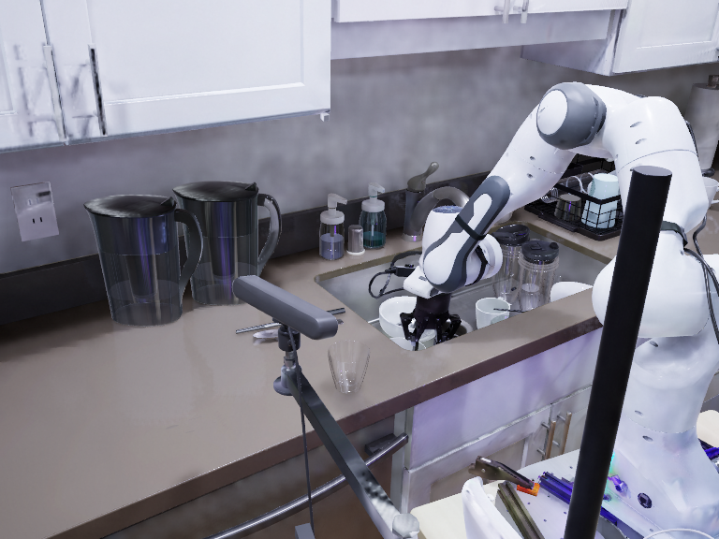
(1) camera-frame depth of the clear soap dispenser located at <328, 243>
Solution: About 1.71 m
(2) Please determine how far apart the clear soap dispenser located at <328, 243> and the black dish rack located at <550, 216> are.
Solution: About 0.72 m
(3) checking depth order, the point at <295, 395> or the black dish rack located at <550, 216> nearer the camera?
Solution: The point at <295, 395>
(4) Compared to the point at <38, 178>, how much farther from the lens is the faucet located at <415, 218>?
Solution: About 0.45 m
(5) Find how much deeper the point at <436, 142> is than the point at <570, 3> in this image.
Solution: About 0.38 m
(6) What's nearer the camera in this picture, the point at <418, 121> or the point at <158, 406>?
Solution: The point at <158, 406>
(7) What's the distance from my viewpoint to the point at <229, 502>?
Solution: About 1.12 m
